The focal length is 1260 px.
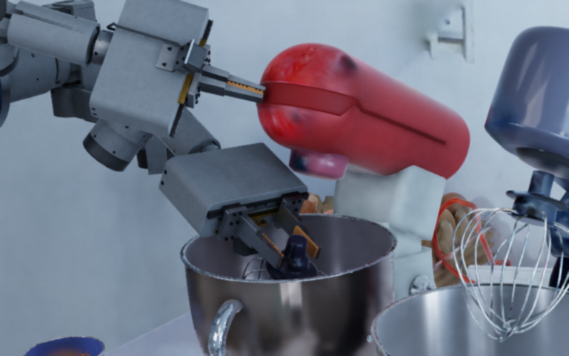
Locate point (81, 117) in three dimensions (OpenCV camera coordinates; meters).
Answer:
(-0.309, -0.092, 1.926)

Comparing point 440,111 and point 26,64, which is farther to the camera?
point 26,64

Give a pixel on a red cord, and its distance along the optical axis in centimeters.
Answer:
[439, 254], 166.3 centimeters

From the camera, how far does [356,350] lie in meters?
1.26

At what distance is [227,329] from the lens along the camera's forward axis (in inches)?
47.42

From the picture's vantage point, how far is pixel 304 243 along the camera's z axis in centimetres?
129.0

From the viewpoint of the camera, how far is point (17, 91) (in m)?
1.83

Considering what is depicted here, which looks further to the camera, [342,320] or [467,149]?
[467,149]

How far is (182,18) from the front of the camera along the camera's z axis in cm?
128.6

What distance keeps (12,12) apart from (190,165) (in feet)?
0.80

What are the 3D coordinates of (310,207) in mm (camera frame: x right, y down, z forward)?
(33, 38, 1647)

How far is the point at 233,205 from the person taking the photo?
130.8 centimetres

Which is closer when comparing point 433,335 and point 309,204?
point 433,335

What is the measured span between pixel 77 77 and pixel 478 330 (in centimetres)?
94.3

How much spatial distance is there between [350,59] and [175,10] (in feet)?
0.61

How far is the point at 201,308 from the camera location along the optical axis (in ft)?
4.17

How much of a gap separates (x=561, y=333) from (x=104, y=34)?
539mm

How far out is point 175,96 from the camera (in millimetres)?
1259
